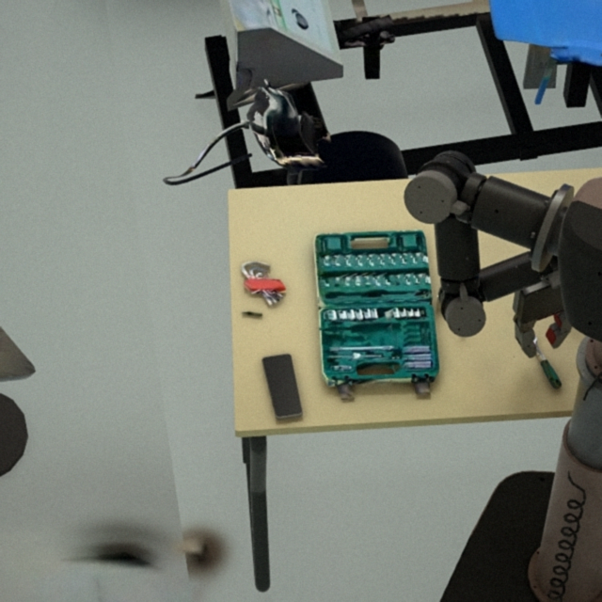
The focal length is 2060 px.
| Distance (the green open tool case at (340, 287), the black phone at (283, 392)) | 1.0 feet |
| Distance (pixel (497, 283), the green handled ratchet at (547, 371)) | 1.5 feet |
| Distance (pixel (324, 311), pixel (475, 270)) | 2.1 feet |
